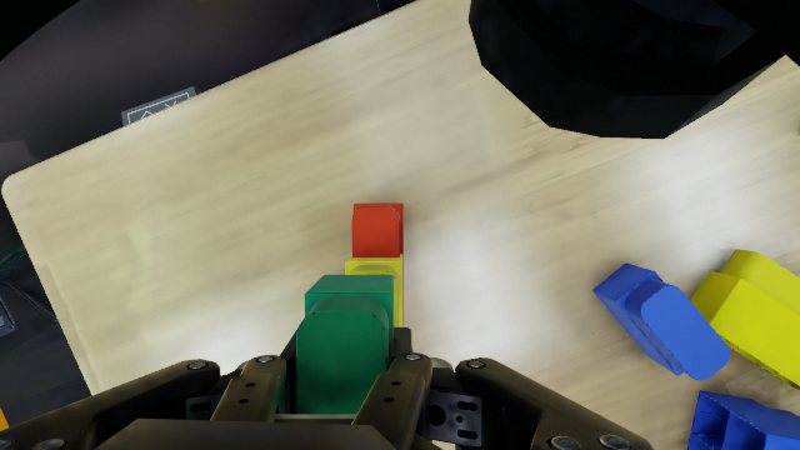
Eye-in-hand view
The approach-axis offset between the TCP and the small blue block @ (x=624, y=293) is eleven centimetres.
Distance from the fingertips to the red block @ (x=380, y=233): ten centimetres.
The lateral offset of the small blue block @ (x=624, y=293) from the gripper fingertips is sixteen centimetres right.
